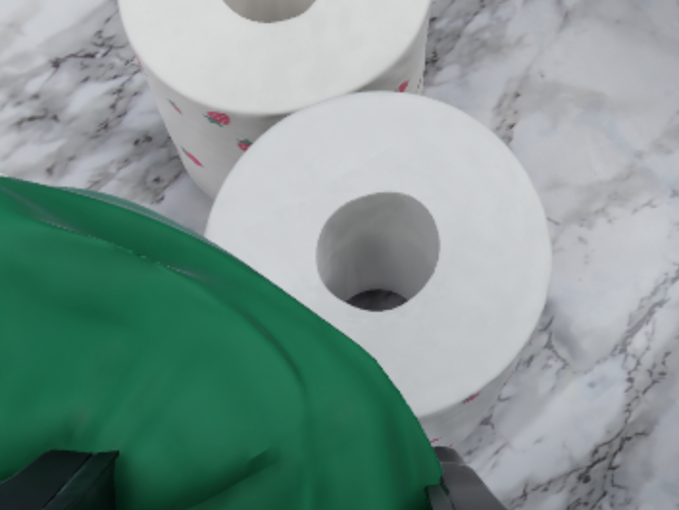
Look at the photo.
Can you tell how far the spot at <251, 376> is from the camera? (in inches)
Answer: 4.9 inches.
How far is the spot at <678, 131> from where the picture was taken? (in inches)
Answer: 18.4 inches.
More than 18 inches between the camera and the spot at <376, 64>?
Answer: No.
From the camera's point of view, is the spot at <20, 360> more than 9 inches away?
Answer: No.
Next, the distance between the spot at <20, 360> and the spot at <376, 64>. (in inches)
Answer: 10.0 inches.
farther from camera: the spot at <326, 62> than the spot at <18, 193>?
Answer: Yes.
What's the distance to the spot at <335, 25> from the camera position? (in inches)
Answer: 14.2 inches.
